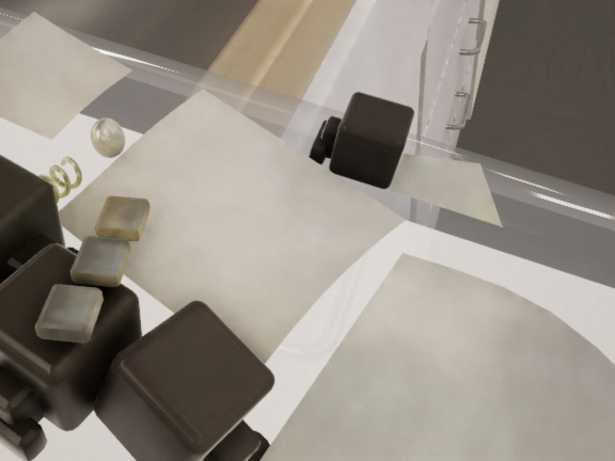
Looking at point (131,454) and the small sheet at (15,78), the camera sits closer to point (131,454).
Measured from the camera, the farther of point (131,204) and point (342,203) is point (342,203).
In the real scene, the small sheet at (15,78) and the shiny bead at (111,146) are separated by 39 millimetres, point to point.
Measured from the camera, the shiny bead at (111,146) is 146 millimetres away.
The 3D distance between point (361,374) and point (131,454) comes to 44 millimetres.
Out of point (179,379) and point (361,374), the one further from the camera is point (361,374).
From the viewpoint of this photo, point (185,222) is 140 millimetres away.
